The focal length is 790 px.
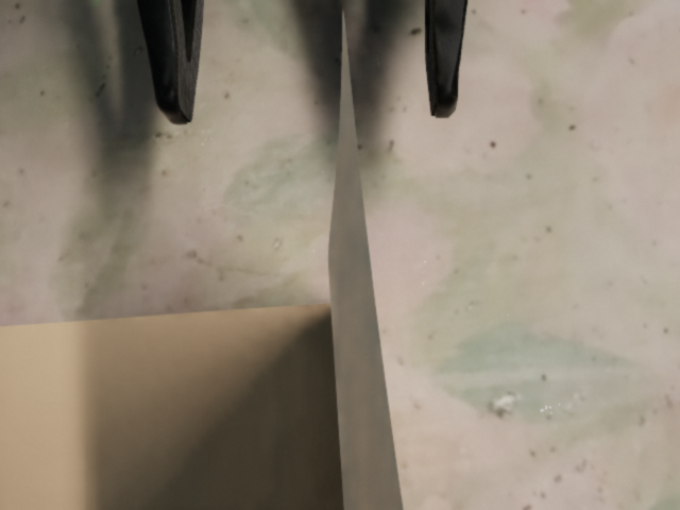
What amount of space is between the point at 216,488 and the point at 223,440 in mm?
12

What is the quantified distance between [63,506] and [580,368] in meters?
0.135

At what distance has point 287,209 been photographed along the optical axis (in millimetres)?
220

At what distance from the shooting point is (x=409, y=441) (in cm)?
20.0

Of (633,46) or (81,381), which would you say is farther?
(633,46)

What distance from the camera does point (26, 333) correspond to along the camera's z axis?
211mm

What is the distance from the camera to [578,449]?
0.649 feet

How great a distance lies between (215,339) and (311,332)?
0.026 meters

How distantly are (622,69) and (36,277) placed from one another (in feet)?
0.581

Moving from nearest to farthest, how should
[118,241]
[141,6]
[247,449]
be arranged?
1. [141,6]
2. [247,449]
3. [118,241]

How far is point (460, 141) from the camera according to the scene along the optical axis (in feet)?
0.738

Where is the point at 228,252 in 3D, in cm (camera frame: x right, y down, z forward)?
(-3.1, -0.1, 21.7)

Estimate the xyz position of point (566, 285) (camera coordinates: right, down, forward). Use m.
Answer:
(0.061, 0.008, 0.211)

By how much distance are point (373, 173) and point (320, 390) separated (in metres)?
0.063

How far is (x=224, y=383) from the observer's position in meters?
0.203

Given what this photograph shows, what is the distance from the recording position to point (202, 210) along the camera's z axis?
221 millimetres

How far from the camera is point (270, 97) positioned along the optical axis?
231mm

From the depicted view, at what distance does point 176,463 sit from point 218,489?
0.041 feet

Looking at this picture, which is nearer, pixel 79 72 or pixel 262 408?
pixel 262 408

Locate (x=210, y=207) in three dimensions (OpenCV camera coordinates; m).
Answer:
(-0.036, -0.013, 0.221)

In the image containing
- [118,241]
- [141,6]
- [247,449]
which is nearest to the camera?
[141,6]

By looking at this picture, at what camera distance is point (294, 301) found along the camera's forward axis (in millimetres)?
212

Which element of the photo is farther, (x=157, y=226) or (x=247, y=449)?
(x=157, y=226)
